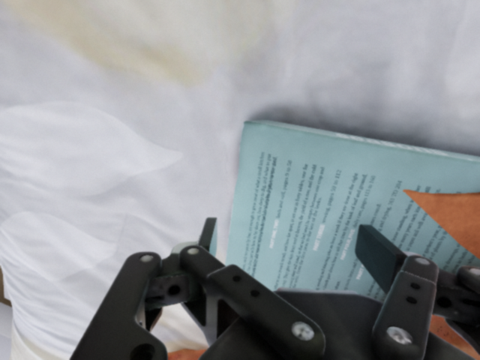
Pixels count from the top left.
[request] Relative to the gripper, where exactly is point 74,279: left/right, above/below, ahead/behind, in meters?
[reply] left by 0.228 / down by 0.120 / forward by 0.103
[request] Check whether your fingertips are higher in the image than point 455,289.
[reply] yes
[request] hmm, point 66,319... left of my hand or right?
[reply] left
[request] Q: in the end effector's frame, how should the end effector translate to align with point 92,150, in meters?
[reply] left by 0.159 / up by 0.041
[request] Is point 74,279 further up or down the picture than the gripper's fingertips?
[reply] down
